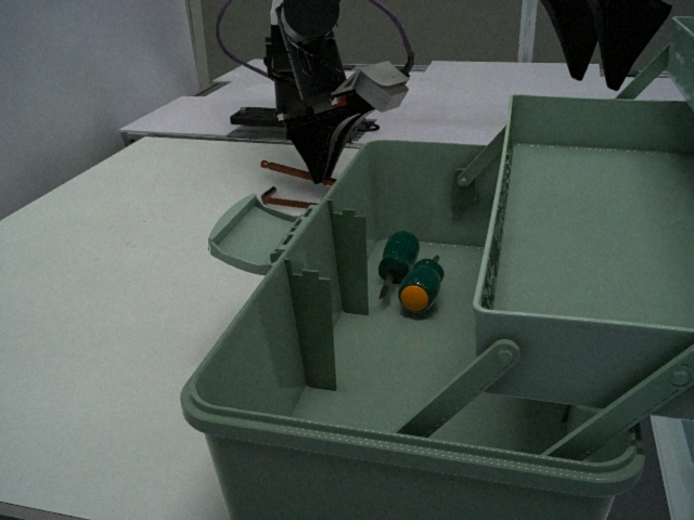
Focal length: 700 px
farthest of the brown thick hex key near (x=290, y=170) and the dark green stubby screwdriver near (x=420, y=284):
brown thick hex key
farthest of pixel (x=71, y=133) and pixel (x=616, y=129):
pixel (x=71, y=133)
farthest of pixel (x=648, y=464) and pixel (x=322, y=273):
pixel (x=322, y=273)
farthest of pixel (x=252, y=102) and pixel (x=445, y=367):
pixel (x=252, y=102)
pixel (x=256, y=254) depth estimate (mm):
510
Euclidean pixel (x=445, y=367)–the brown thick hex key near (x=290, y=170) (mm):
434
spatial distance pixel (x=648, y=464) to the dark green stubby screwdriver near (x=420, y=284) (mm):
216
